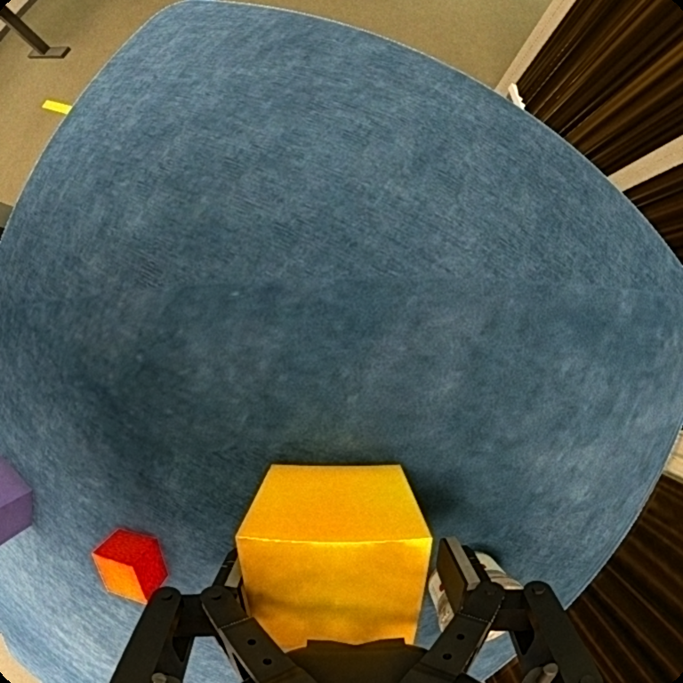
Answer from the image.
**Question:** The red cube located at (136, 572) nearer to the lens than pixel (25, 503)?
**Answer:** Yes

**Question:** Pixel (269, 680) closer than 23 millimetres to the lens?
**Answer:** No

**Question:** For this image, is pixel (249, 597) less than 50 millimetres away from the camera?
**Answer:** No

